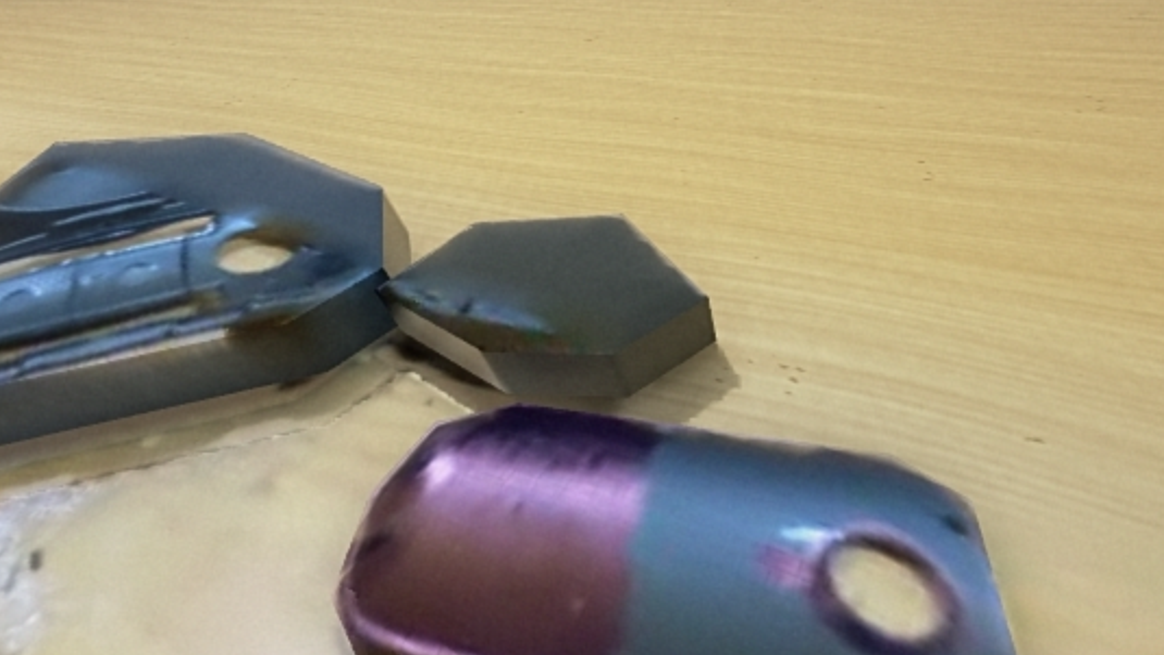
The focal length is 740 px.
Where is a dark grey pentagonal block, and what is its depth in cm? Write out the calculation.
Position in the image: (538, 290)
Endpoints: (394, 318), (709, 300)
Size in pixels = √((709 - 394)² + (318 - 300)²) = 316 px
Actual size ≈ 4.5 cm
Distance from the camera = focal length × actual size / size in pixels = 740 × 4.5 / 316 = 10.5 cm
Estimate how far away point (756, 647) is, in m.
0.064
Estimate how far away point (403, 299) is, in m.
0.103
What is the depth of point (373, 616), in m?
0.071
